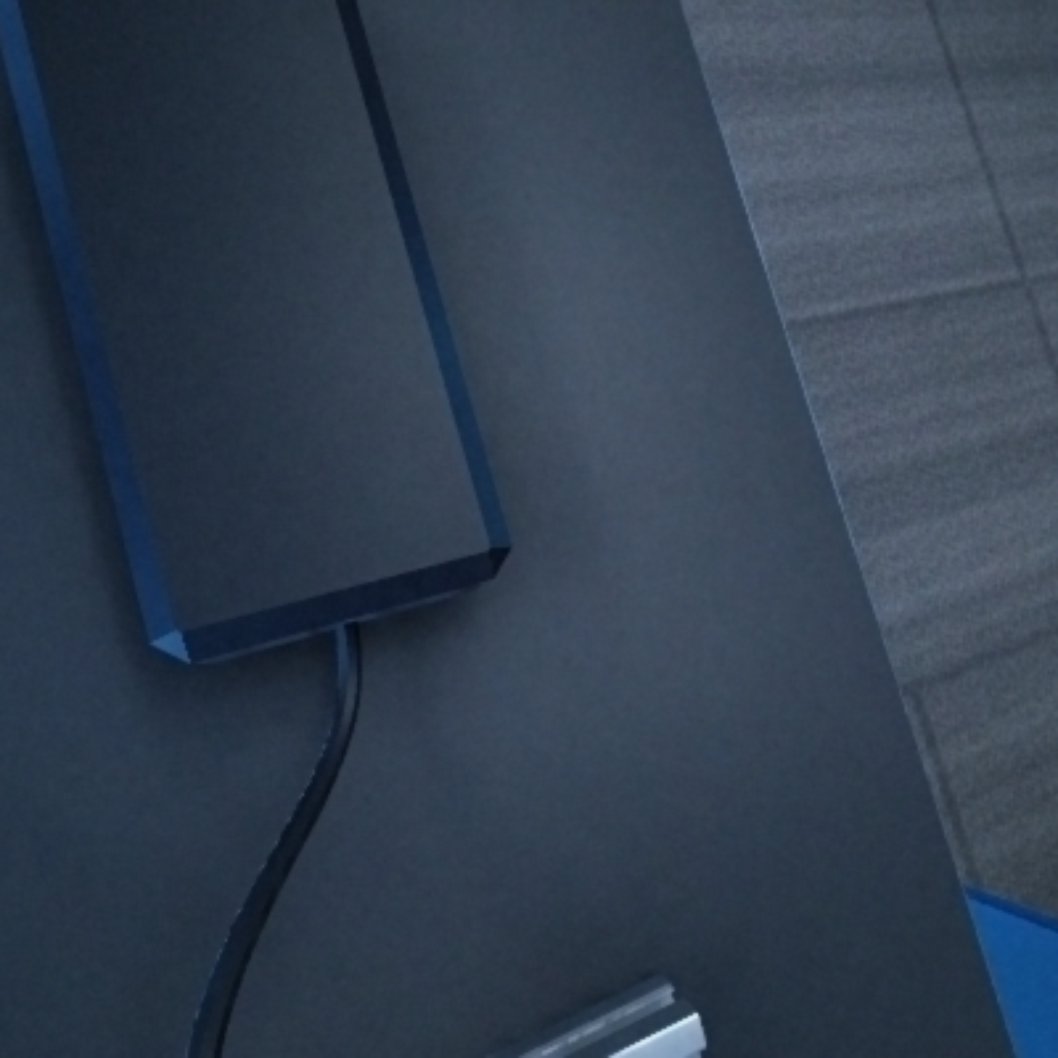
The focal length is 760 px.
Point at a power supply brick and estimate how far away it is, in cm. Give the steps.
Location: (279, 207)
Opposite edges: (74, 339), (428, 250)
Span in the image = √((428 − 74)² + (339 − 250)²) = 365 px
True span ≈ 6.1 cm
Depth = focal length × true span / span in the image = 760 × 6.1 / 365 = 12.7 cm
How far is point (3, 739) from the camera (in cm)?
14.1
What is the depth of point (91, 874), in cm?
14.2
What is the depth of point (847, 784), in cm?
19.2
